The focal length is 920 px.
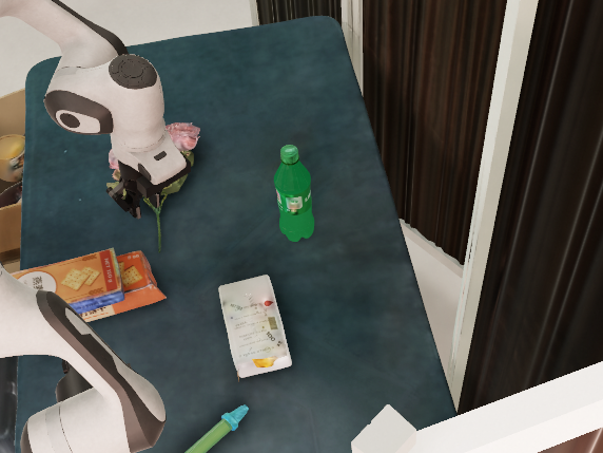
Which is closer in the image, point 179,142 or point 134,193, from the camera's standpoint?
point 134,193

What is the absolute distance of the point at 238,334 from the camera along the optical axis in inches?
61.29

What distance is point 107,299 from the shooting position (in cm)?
158.1

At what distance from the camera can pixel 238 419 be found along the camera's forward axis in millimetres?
1491

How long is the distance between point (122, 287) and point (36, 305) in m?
0.526

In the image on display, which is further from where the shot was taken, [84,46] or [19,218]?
[19,218]

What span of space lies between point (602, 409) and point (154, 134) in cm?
106.6

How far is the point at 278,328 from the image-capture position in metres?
1.558

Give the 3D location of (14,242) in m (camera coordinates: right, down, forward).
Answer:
(-0.686, 0.038, 2.218)

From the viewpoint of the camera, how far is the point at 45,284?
1.586 meters

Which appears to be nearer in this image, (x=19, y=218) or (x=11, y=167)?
(x=19, y=218)

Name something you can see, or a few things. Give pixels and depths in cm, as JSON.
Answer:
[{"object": "green plastic bottle", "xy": [298, 194], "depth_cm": 161.1}]

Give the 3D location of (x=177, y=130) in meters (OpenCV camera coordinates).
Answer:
(-0.245, -0.190, 1.832)

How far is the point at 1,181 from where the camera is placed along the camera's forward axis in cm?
250.8

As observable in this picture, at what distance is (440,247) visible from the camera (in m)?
2.460

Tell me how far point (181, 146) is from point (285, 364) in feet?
1.725

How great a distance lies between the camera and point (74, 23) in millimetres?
1439

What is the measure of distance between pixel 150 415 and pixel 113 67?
52.9cm
